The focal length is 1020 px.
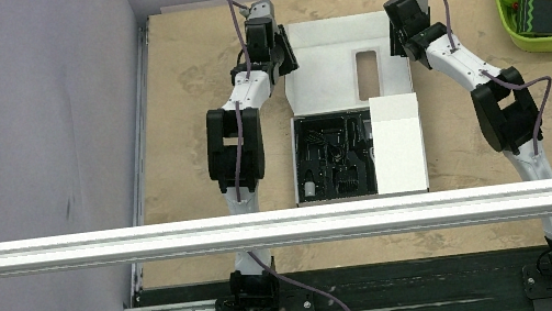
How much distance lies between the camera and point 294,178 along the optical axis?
83.46 inches

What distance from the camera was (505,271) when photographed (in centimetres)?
200.5

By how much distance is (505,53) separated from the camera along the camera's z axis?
225.3cm

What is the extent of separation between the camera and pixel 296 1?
2420 millimetres

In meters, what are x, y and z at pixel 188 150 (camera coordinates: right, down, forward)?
(-0.194, -0.012, 2.273)

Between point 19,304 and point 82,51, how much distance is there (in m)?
0.642

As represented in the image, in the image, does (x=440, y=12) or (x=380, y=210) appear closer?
(x=380, y=210)

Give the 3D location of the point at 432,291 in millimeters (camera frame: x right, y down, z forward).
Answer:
(310, 269, 2012)

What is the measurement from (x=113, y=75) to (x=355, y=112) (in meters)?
0.534

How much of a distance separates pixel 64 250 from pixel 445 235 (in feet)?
3.680

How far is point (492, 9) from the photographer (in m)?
2.315

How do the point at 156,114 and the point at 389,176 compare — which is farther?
the point at 156,114

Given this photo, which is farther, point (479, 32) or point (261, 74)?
point (479, 32)

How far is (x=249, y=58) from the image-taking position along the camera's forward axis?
2.027 metres

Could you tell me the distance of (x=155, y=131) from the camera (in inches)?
91.01

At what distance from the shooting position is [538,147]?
1.807 m

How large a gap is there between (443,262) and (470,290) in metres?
0.086
